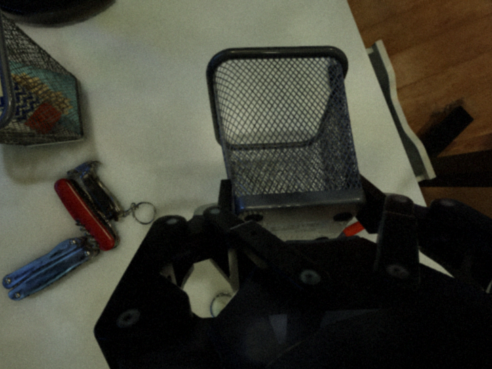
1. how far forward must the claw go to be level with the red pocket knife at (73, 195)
4.0 in
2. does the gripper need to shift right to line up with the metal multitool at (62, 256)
no
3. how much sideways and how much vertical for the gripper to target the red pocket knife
left 8.1 in / down 1.9 in
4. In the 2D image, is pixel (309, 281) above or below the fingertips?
below
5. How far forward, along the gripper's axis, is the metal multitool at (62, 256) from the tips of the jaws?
3.1 in
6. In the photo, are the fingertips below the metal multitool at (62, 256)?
no
